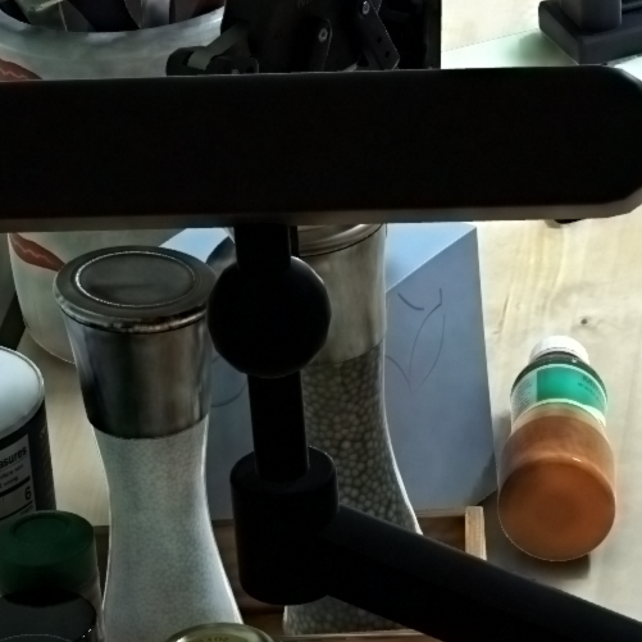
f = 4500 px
What is the true 3D distance from pixel x=363, y=605 to pixel x=132, y=360? No need to be exact. Tell me briefly.
Answer:
The Euclidean distance from pixel x=363, y=605 to pixel x=132, y=360 measures 0.8 m.
What is the true 3D distance from pixel x=231, y=322 to the brown bottle @ x=569, y=467? No need to be exact. Answer in a sentence.
Answer:
The Euclidean distance from pixel x=231, y=322 to the brown bottle @ x=569, y=467 measures 1.0 m.
What is the true 3D distance from pixel x=62, y=458 to pixel x=13, y=360? No need to be exact. Tell me briefly.
Answer:
The Euclidean distance from pixel x=62, y=458 to pixel x=13, y=360 measures 0.2 m.
How much distance separates the camera from the brown bottle @ x=569, y=467? No need to be exact. Answer in a sentence.
Answer:
The distance from the camera to the brown bottle @ x=569, y=467 comes out to 1.9 m.
How far back from the lens is pixel x=62, y=458? No need to be exact. Tell me briefly.
Answer:
In camera coordinates, pixel x=62, y=458 has a depth of 2.1 m.
Find the distance between pixel x=524, y=399 and the camera. No need to be exact. Answer in a sentence.
Answer:
From where the picture was taken, pixel x=524, y=399 is about 2.0 m away.
